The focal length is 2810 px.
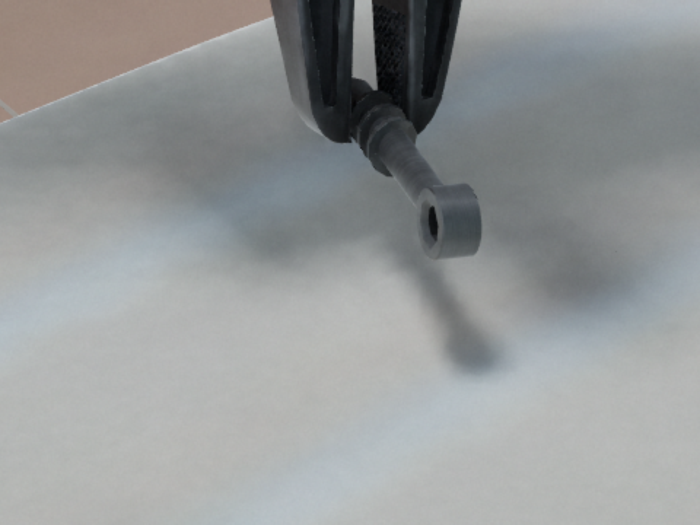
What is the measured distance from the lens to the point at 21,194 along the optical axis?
59.3 cm

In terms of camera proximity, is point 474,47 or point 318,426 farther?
point 474,47

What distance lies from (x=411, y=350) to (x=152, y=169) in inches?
3.32

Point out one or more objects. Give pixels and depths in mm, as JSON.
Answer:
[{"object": "swing bolt", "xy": [397, 155], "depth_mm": 545}]

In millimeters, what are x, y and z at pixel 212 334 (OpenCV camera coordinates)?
(-27, 14, 551)

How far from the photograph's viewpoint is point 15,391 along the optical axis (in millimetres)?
539

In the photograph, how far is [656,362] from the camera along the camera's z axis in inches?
21.29

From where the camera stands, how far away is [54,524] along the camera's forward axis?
0.508 meters

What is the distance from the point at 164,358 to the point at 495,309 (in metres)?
0.066

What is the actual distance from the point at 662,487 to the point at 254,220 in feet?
0.376

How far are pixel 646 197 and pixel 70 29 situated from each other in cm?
91.0

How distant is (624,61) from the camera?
0.631 meters

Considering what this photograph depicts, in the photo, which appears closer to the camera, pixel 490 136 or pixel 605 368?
pixel 605 368

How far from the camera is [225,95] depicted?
622mm

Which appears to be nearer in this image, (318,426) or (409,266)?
(318,426)

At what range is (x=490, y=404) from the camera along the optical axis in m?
0.532

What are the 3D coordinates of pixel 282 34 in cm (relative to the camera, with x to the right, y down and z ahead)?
(-1.4, -4.5, 56.1)

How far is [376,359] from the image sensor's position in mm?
543
